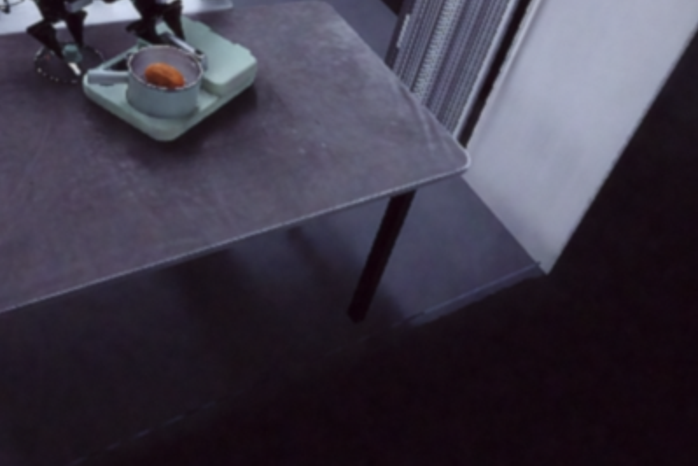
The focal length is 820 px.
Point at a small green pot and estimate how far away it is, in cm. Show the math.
Location: (142, 93)
Opposite edges: (87, 82), (200, 82)
Size in pixels = 200 − 87 = 113 px
Actual size ≈ 23.7 cm
Depth = focal length × actual size / size in pixels = 820 × 23.7 / 113 = 172.0 cm
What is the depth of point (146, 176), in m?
1.780
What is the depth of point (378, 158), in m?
2.048
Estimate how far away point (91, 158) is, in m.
1.770
